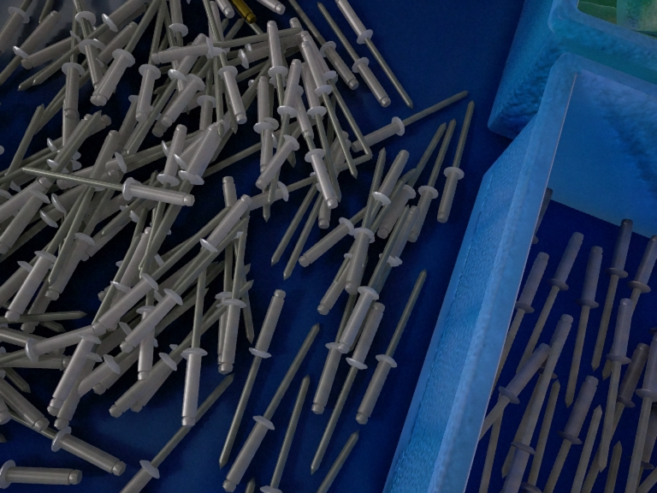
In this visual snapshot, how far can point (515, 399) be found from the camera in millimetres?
128

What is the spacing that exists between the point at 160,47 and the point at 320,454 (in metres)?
0.13

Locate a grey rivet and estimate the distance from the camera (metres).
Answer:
(350, 335), 0.128 metres

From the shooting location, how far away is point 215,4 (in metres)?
0.16

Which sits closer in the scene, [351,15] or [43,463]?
[43,463]

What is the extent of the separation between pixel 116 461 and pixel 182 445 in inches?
0.60

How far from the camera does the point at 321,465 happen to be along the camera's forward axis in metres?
0.13

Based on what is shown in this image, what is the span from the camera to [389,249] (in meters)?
0.14

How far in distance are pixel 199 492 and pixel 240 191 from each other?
0.08 metres

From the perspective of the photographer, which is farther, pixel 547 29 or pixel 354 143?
pixel 354 143

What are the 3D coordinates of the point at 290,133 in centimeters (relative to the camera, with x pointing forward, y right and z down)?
(15.2, -1.1, -3.4)

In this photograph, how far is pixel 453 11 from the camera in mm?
179

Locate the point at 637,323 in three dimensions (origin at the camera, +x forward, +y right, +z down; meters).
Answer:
(0.146, 0.089, 0.022)

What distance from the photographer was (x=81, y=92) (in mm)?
155

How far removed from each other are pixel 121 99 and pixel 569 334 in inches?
5.86

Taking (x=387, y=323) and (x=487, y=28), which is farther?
(x=487, y=28)

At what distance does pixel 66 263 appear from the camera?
5.10 inches

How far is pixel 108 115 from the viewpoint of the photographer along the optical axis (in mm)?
154
